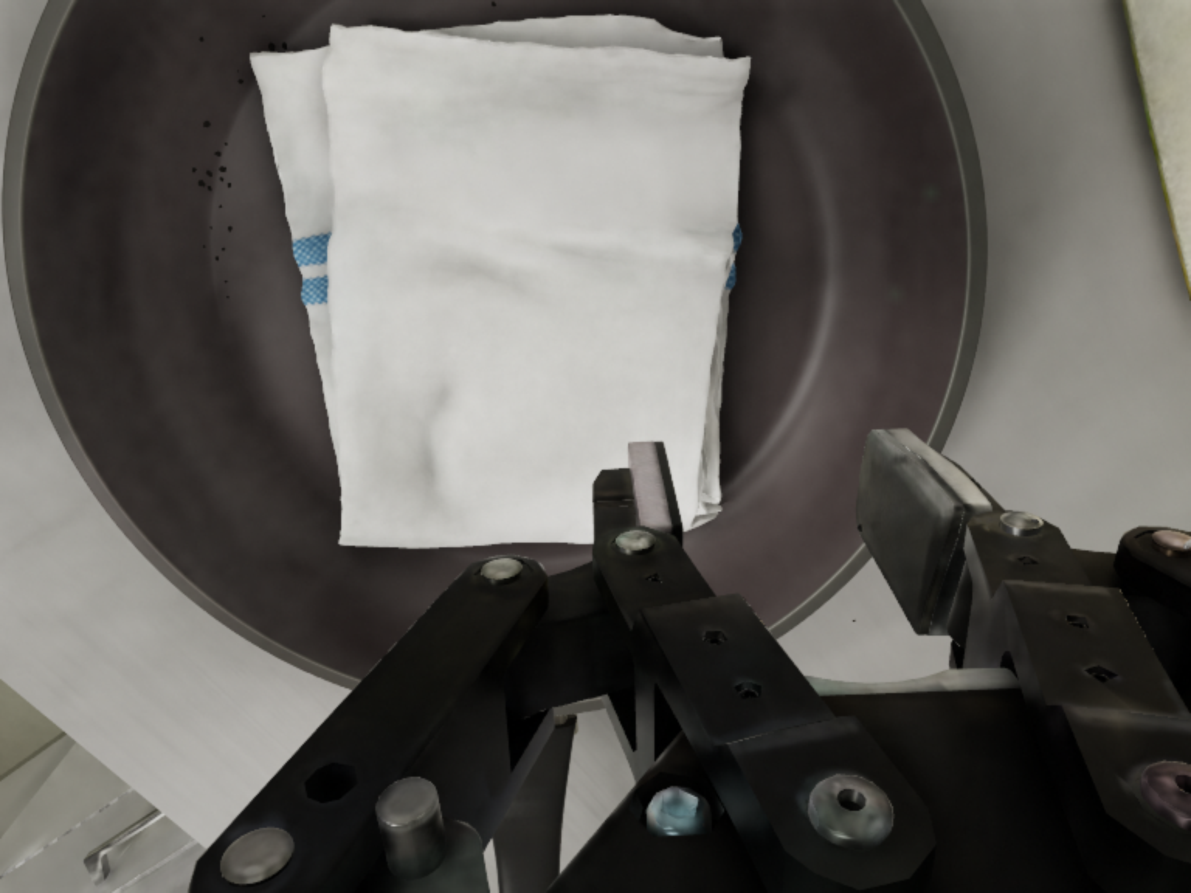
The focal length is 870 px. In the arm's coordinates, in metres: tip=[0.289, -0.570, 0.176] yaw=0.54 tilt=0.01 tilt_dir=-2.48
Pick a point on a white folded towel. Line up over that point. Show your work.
White folded towel: pixel (464, 377)
Going straight down, the gripper lands at: (680, 303)
Gap right in the picture ≈ -0.080 m
Gap up in the picture ≈ -0.026 m
Picture right, in the arm's axes = (cos(yaw), sin(yaw)) = (cos(0.54), sin(0.54)) = (0.858, 0.514)
Picture up, in the arm's axes = (-sin(yaw), cos(yaw)) = (-0.514, 0.858)
Move = gap right * picture right + gap up * picture up = -0.080 * (0.858, 0.514) + (-0.026) * (-0.514, 0.858) = (-0.055, -0.063) m
Target = tip + move = (0.289, -0.570) + (-0.055, -0.063) = (0.234, -0.633) m
Distance to move = sqrt((-0.055)^2 + (-0.063)^2) = 0.084 m
Lined up to begin with (within 0.02 m)? 0.084 >= 0.02, so no
